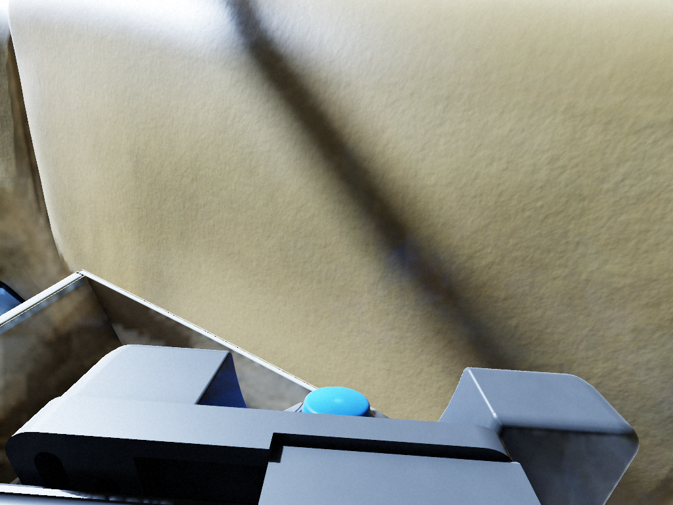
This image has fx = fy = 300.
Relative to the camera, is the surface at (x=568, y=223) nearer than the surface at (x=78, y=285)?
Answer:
Yes
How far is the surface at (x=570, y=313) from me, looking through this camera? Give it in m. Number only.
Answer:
0.139
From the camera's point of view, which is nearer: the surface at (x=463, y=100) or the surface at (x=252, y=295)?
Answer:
surface at (x=463, y=100)
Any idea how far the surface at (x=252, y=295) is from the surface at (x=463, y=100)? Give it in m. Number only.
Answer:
0.171
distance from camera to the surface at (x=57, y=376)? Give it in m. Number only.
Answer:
0.201
